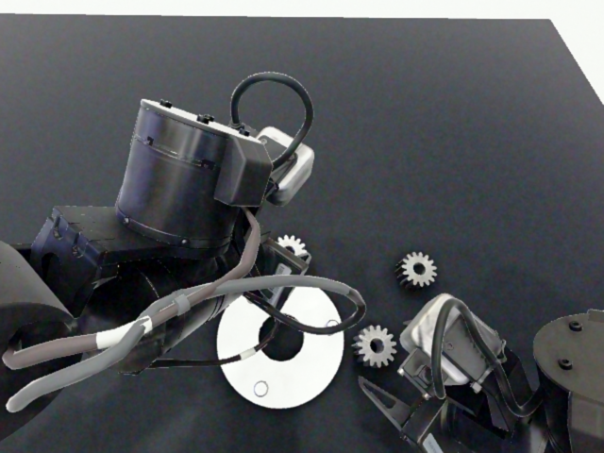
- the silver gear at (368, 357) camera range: 13.4 in
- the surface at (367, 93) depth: 20.7 in
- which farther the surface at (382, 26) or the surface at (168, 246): the surface at (382, 26)
